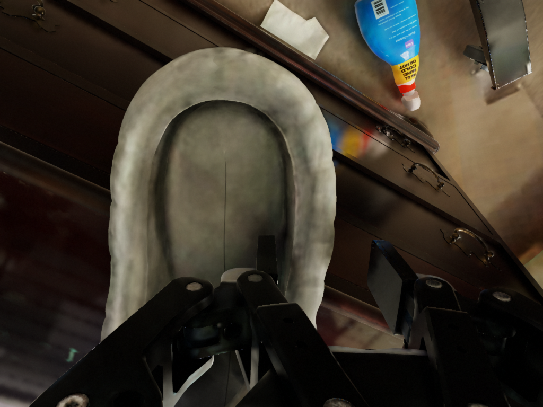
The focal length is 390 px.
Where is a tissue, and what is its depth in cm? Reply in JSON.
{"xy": [298, 37], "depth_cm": 88.7}
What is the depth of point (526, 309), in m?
0.112
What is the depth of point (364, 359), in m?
0.091
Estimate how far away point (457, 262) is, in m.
0.453
